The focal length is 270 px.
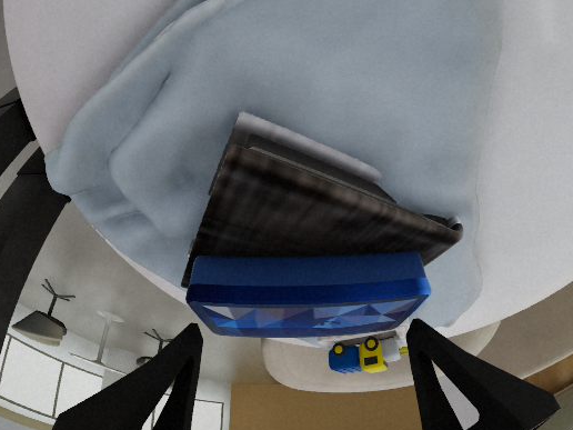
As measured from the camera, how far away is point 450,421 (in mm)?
76

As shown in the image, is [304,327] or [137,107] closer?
[137,107]

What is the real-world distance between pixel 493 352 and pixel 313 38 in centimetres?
136.5

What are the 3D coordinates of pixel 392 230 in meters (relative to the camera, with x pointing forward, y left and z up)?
(0.089, -0.037, -0.006)

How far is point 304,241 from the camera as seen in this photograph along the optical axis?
93 millimetres

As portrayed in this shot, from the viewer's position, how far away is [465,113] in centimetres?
7.1

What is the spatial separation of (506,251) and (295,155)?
212 mm

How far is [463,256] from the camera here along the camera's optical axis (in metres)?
0.145

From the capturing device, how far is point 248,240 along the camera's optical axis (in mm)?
93

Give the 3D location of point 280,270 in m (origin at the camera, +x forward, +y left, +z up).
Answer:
(0.094, 0.002, -0.020)

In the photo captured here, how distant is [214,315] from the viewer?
9.7 centimetres

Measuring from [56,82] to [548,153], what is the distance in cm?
24.6

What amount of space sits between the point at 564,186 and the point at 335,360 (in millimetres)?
225

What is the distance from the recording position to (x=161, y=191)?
97mm

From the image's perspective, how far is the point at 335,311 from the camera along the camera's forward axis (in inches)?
3.68

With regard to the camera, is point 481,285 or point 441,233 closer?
point 441,233

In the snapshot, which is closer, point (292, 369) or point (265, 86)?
point (265, 86)

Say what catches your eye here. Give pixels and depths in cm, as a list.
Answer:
- blue rectangular case [338, 283]: 9.0 cm
- dark wallet [272, 178]: 7.1 cm
